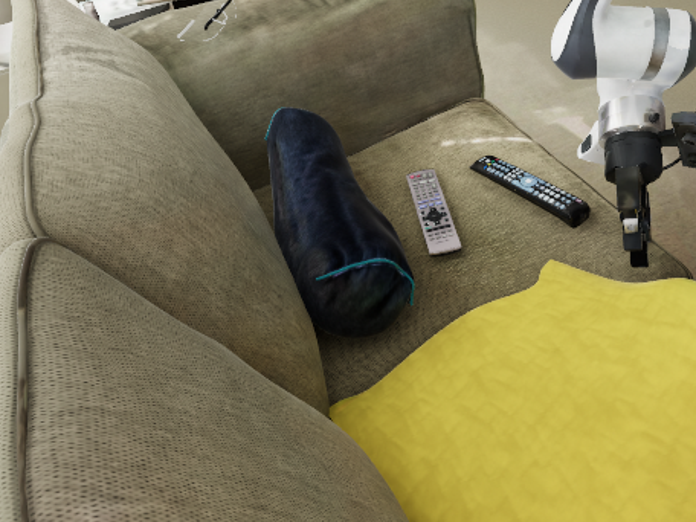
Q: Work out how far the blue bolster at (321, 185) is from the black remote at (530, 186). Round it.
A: 34cm.
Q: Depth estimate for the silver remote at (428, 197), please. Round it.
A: 108cm.
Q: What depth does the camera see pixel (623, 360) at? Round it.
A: 77cm.
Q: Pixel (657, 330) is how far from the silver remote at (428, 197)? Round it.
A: 42cm.
